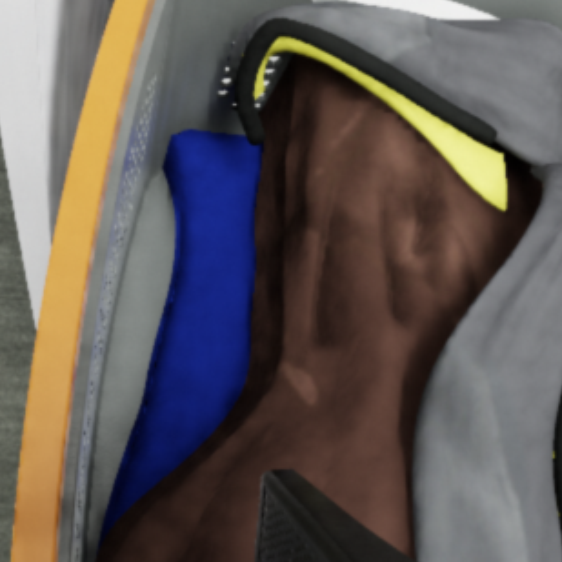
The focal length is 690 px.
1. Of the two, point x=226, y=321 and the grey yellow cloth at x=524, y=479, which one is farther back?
point x=226, y=321
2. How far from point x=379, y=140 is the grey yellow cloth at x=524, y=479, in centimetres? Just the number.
15.5
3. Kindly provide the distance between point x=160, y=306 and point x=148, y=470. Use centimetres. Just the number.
9.4
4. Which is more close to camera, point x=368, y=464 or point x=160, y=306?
point x=368, y=464
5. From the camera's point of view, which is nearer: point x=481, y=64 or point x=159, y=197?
point x=481, y=64
